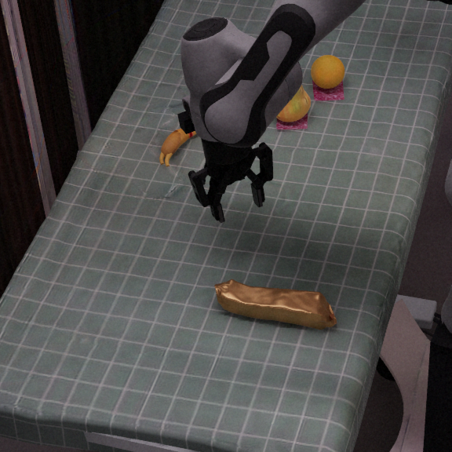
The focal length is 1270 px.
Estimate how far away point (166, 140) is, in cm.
229.0
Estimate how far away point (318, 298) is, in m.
1.94
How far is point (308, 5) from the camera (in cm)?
163.2
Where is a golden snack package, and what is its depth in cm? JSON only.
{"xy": [278, 300], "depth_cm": 193.9}
